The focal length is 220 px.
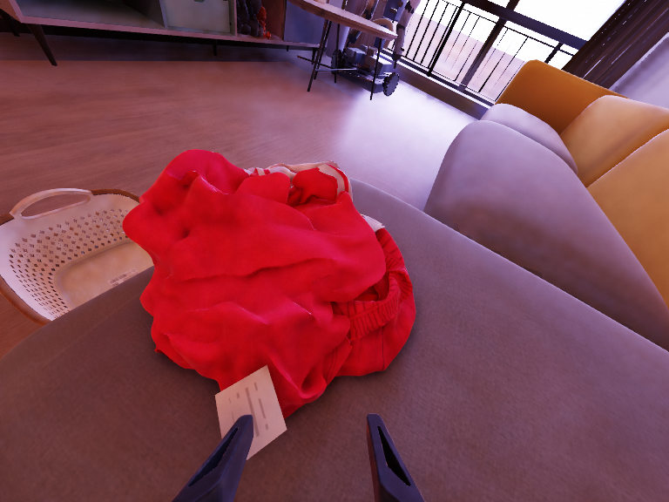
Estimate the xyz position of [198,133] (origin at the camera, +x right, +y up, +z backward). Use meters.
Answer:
(-0.587, 0.505, -0.960)

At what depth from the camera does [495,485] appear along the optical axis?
0.156 m

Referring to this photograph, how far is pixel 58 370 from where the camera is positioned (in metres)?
0.154

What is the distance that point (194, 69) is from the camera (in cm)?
136.3

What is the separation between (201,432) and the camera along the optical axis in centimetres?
14.1

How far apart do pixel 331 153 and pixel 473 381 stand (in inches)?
46.35

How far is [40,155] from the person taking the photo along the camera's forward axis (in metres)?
0.668

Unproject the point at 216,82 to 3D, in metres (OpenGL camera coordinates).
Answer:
(-0.707, 1.009, -1.333)

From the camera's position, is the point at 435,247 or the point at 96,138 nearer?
the point at 435,247

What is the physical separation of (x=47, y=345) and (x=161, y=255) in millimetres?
113

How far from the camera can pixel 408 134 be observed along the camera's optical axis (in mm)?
1719

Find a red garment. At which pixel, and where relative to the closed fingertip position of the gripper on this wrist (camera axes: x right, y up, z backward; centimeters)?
(273, 351), offset (-2.8, 0.2, -4.9)

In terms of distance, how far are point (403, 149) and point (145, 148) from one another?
54.46 inches

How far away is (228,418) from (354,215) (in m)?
0.171

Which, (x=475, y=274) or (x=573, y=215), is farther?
(x=573, y=215)

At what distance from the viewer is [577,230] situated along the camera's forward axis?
1.813 ft

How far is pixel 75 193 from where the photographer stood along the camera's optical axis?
0.448 m

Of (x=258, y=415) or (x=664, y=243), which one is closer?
(x=258, y=415)
